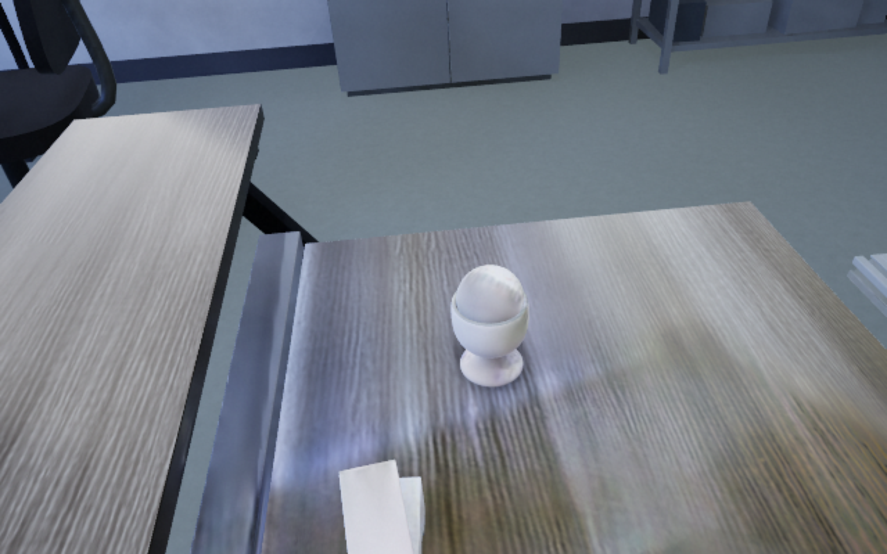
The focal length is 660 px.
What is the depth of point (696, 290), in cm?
49.7
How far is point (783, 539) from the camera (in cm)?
33.5
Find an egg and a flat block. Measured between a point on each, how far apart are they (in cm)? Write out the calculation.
Egg: at (485, 286), depth ≈ 39.0 cm
Flat block: at (374, 525), depth ≈ 30.3 cm
Offset in the image plane ≈ 12.3 cm
Depth offset = 39.0 − 30.3 = 8.7 cm
Total distance = √(offset in the image plane² + depth offset²) = √(12.3² + 8.7²) = 15.1 cm
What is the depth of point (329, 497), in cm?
36.9
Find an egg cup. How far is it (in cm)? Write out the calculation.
Position in the image: (485, 352)
Edges: (457, 339), (523, 340)
Apparent size = √((523 − 457)² + (340 − 339)²) = 66 px
Actual size ≈ 4.1 cm
Depth = focal length × actual size ÷ apparent size = 660 × 4.1 ÷ 66 = 41.0 cm
